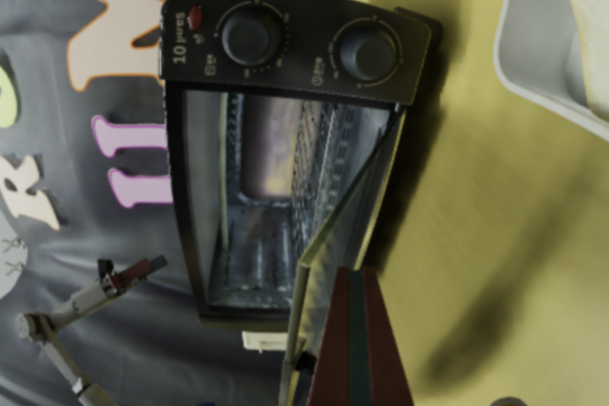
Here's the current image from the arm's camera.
Looking down the gripper's axis, the fingertips are behind the black toaster oven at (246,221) by 13.3 in.
To reach the spot at (191,267), the hand has to go left.
Relative to my fingers, the black toaster oven is on my left.
The separation between the fingertips and the spot at (342,12) measures 6.3 in.
The side-to-side move that centers the gripper on the spot at (362,4) is 0.2 in right.
Only counting the approach direction, the spot at (191,267) is forward of the fingertip plane by 6.0 in.
